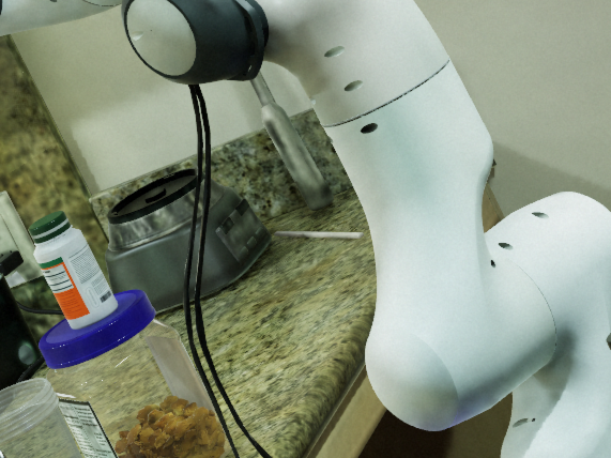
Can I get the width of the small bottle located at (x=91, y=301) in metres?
0.05 metres.
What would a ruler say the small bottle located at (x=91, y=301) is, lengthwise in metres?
0.09 metres.
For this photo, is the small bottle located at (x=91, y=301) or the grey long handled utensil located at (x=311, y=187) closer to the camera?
The small bottle.
